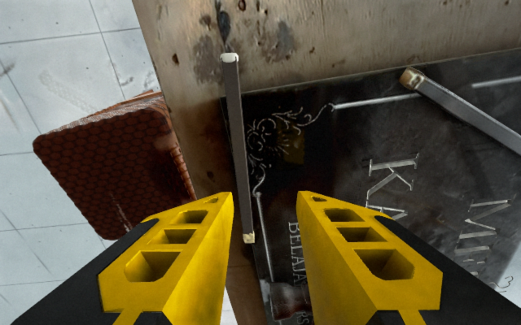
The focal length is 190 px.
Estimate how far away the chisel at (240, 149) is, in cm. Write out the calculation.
True span ≈ 12.8 cm
Edge pixels: (228, 52), (253, 242)
Span in the image = √((253 - 228)² + (242 - 52)²) = 192 px
Depth = focal length · true span / span in the image = 190 · 12.8 / 192 = 12.7 cm
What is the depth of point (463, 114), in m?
0.113
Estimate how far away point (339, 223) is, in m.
0.061
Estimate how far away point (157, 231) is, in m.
0.059
